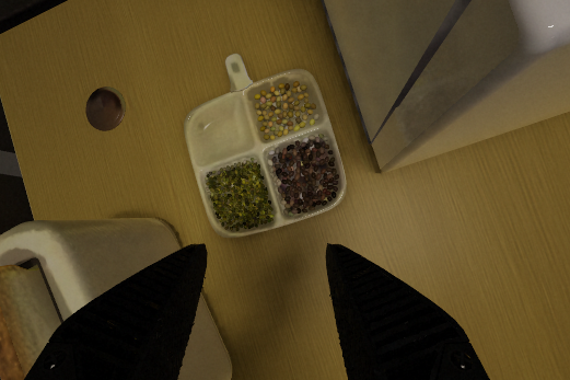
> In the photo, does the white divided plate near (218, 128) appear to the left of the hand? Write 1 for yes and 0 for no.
1
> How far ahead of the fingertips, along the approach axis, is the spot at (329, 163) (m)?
0.209 m
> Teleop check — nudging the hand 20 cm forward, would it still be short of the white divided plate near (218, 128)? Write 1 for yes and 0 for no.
1
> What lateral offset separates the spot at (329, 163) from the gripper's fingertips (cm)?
Right by 6.3 cm
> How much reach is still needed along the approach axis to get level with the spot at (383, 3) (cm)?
12.2 cm
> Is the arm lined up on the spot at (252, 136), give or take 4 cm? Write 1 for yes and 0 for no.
0
